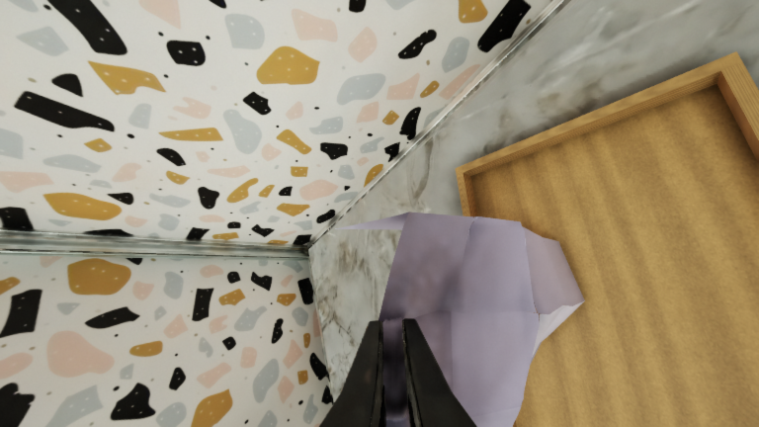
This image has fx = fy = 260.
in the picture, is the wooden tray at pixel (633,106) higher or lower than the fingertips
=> Higher.
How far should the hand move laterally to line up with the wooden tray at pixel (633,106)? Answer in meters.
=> 0.176 meters to the right.
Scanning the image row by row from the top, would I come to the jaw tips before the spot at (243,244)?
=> No.
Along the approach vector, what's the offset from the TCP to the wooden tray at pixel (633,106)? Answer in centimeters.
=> Approx. 13.8 centimeters.
